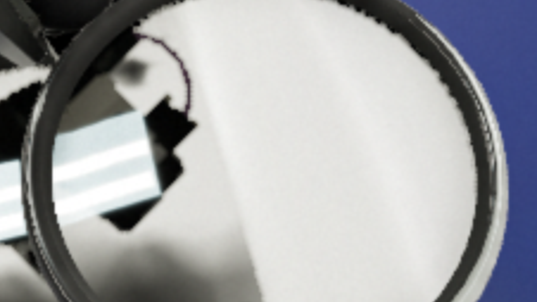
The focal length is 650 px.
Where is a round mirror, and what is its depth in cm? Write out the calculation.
Position in the image: (293, 258)
Opposite edges: (21, 185), (507, 185)
Apparent span = 507 - 21 = 486 px
Physical span ≈ 7.8 cm
Distance from the camera = focal length * physical span / apparent span = 650 * 7.8 / 486 = 10.4 cm
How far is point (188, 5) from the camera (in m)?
0.121
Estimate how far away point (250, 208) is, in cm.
10.3
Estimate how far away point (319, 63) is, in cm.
11.5
